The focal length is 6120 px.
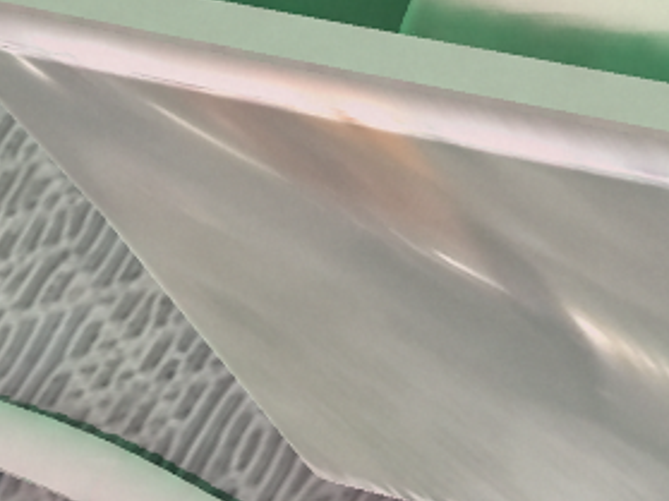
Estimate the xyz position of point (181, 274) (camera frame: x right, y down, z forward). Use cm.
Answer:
(-1.5, 0.2, 58.3)

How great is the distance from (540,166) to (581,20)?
0.046m

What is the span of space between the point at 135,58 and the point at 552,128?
0.048 meters

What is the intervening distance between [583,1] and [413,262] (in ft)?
0.103

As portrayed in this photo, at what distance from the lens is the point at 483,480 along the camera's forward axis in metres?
0.588

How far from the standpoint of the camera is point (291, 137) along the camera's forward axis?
54.2 cm

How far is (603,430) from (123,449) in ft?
0.248

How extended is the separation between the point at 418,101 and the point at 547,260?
23mm

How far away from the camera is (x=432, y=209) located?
0.540 meters

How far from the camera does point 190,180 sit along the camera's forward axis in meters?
0.562

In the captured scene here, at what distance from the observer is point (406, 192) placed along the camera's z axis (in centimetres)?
53.9

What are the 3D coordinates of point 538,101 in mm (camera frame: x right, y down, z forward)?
(17, -12, 503)

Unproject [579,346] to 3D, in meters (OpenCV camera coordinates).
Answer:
(0.022, 0.009, 0.550)

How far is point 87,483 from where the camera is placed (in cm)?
62.1

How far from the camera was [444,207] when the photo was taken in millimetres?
538

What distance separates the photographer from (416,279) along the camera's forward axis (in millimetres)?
555

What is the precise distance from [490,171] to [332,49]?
19mm

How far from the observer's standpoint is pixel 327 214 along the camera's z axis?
55.3 cm
